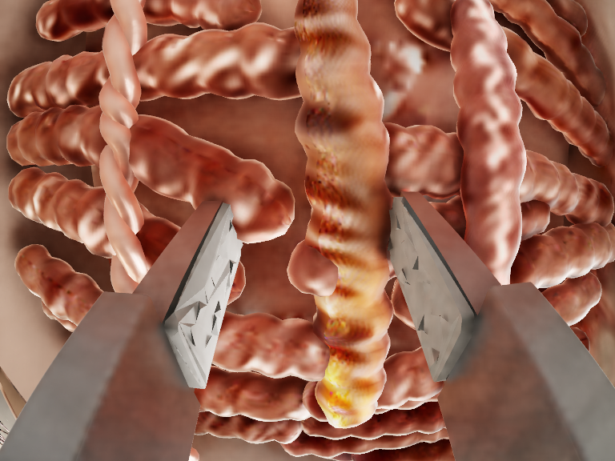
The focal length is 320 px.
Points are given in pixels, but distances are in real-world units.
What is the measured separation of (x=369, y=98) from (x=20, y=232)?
0.460ft

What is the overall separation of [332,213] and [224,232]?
2.4 centimetres

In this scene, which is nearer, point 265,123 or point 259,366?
point 259,366

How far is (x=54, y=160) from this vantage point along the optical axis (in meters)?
0.07

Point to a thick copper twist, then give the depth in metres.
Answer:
(351,330), 0.074 metres

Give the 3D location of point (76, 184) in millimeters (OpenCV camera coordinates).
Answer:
(-68, -13, 75)

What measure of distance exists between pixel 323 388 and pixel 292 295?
0.146ft

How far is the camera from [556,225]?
112 millimetres

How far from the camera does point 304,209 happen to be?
0.11m

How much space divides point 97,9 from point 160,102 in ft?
0.14

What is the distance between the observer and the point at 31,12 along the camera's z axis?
0.07m

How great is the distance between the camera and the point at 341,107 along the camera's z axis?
0.06 meters

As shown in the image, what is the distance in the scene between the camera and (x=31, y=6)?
0.220 ft

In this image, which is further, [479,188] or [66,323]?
[66,323]

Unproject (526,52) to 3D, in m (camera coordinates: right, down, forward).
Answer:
(0.063, -0.051, 0.066)

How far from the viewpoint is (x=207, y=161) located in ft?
0.22

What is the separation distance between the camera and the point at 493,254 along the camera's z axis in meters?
0.07
